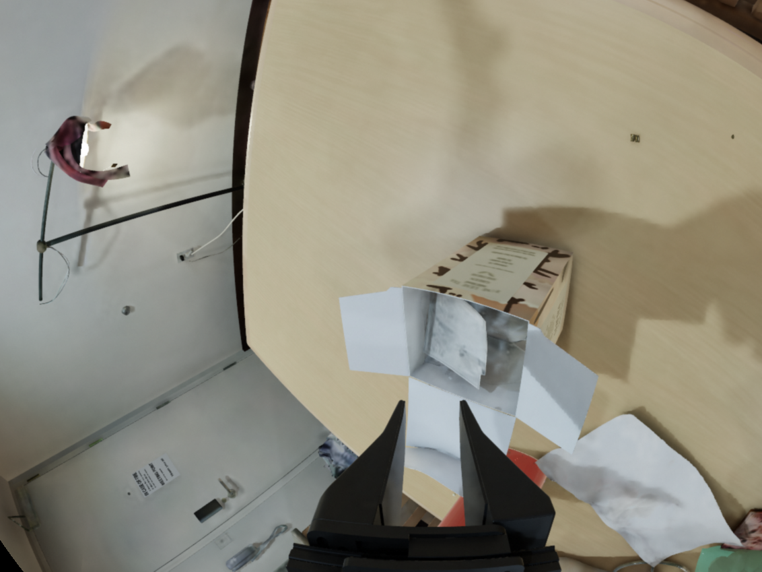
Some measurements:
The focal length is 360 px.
**Question:** Which way and how far, on each of its three axes, should the hand travel to reach the open box at (x=369, y=332)?
**Answer:** left 4.1 centimeters, up 1.6 centimeters and forward 6.7 centimeters

**Question:** vertical distance from gripper axis to the white sheet at (x=638, y=493) (end-effector frame)?
**Answer:** down 19.3 centimeters

**Question:** Report fingertip-to-point at (x=643, y=509) range.
**Answer:** roughly 34.1 centimeters

**Question:** Next target the point at (x=647, y=157): what gripper-frame move gets the fingertips there?
**Answer:** right 14.4 centimeters, up 13.4 centimeters and forward 5.7 centimeters

**Question:** Which way and how far, horizontally and vertically, to line the fingers up with the point at (x=487, y=219)?
**Answer:** right 4.5 centimeters and up 8.6 centimeters

